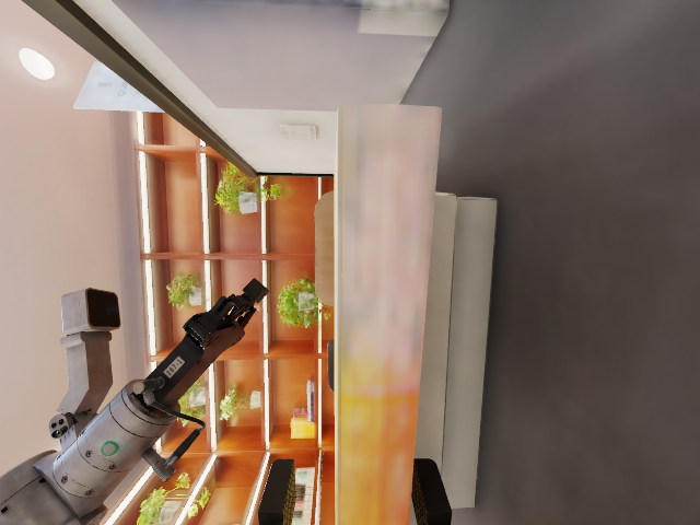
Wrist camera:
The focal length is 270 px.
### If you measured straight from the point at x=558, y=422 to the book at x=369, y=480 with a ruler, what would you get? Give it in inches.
3.0

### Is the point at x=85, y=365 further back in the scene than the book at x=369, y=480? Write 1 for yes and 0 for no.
1

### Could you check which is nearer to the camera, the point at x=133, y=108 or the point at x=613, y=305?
point at x=613, y=305

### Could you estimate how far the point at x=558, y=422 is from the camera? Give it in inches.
3.9

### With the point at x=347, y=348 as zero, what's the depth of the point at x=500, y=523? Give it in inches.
2.8

